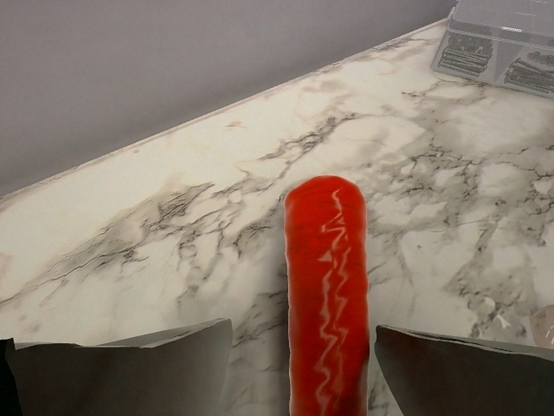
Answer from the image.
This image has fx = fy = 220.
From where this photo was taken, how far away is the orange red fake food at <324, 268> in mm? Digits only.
91

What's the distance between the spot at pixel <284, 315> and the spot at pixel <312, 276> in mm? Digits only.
36

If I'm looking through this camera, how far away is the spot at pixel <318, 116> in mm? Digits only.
201

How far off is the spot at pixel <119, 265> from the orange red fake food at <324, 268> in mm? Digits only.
116

